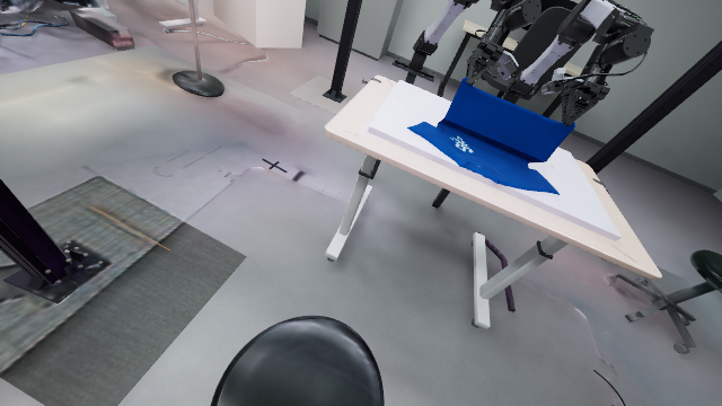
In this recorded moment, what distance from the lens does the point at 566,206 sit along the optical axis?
76.7cm

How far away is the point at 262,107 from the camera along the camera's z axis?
1917mm

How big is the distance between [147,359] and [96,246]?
487 millimetres

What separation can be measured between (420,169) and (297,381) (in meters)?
0.563

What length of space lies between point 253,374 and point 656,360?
6.487 feet

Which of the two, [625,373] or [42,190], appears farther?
[625,373]

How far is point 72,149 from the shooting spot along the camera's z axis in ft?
4.005

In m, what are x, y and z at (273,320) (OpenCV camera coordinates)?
(-0.323, 0.435, 0.960)

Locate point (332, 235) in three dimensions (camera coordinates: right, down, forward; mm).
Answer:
(-144, 161, 1303)

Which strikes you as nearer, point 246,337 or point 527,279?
point 246,337

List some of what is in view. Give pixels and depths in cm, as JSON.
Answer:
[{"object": "white mat", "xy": [561, 174], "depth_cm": 92.0}]

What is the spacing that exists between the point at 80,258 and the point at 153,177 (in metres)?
0.460

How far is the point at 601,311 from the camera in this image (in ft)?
4.802

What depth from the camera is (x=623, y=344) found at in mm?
1346

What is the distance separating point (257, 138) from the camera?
1.661 m

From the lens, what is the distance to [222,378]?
47.5 centimetres

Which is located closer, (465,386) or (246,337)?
(246,337)

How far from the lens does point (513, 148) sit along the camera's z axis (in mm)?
793
